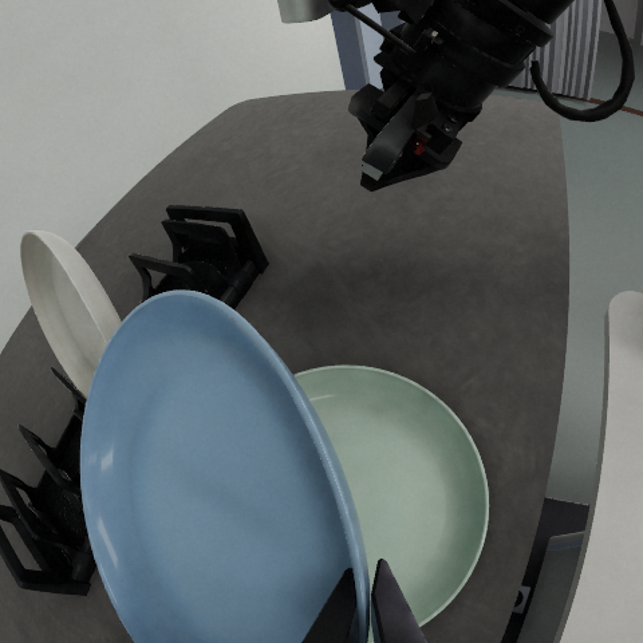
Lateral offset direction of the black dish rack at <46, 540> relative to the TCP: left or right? With respect to the fingers, the black dish rack at <46, 540> is located on the left.
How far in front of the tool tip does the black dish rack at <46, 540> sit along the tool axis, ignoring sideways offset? Moving straight along its axis, the tool tip reaches the level of the black dish rack at <46, 540> after 5.2cm.
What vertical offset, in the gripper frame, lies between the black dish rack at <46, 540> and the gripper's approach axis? Relative to where the jaws point in the wrist view, the black dish rack at <46, 540> is 11.3cm down.
